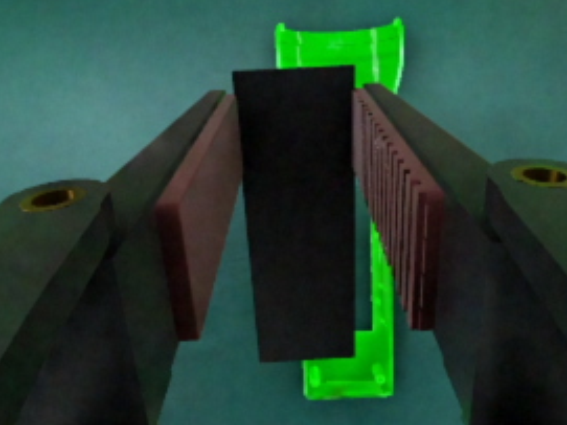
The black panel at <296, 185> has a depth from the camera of 129 millimeters.
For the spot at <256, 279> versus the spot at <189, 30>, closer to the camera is the spot at <256, 279>.
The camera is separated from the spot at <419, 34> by 213 millimeters.
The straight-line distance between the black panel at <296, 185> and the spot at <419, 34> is 129 millimeters.
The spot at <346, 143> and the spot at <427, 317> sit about 67 millimeters from each other.
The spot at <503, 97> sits 217 millimeters from the camera.
